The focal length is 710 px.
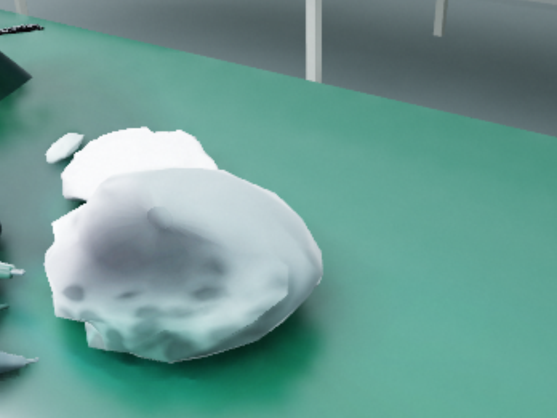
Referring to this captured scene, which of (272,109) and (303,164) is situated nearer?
(303,164)

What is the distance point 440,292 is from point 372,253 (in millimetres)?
59

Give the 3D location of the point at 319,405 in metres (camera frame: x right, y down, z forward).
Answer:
(0.021, 0.103, 0.376)

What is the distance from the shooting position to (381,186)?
575 millimetres

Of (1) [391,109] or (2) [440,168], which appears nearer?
(2) [440,168]

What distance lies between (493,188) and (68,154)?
36.6 cm

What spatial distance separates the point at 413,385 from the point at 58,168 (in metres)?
0.374

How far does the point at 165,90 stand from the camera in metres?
0.770

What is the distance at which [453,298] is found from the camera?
0.450 meters

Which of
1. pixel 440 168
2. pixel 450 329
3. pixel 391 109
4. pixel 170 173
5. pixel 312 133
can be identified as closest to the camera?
pixel 450 329

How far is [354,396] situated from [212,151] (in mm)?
315

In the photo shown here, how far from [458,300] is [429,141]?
22.9 cm

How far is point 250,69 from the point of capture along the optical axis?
81.9 centimetres

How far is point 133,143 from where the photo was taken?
0.579 m

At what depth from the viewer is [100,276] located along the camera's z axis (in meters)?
0.415

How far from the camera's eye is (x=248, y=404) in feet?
1.241

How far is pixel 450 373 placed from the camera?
39.4cm

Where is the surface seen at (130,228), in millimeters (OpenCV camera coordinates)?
(-91, 12, 433)

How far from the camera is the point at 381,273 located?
18.70 inches

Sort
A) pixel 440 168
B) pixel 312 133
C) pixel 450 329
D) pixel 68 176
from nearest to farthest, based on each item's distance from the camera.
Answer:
pixel 450 329
pixel 68 176
pixel 440 168
pixel 312 133

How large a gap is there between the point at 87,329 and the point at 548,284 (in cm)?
29.1

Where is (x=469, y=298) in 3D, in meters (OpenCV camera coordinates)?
(0.120, 0.056, 0.450)

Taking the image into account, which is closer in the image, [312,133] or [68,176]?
[68,176]
